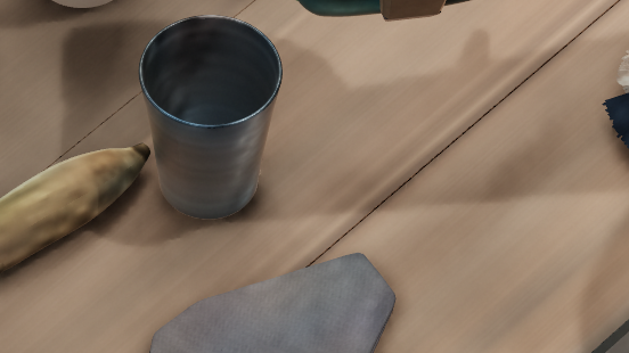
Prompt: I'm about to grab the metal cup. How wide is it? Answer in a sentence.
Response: I'd estimate 0.07 metres.

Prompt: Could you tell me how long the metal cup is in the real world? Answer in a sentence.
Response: My estimate is 0.11 metres.

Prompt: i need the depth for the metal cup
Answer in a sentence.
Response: I'd estimate 2.56 metres.

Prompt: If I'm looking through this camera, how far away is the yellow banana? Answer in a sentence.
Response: The camera is 2.52 metres from the yellow banana.

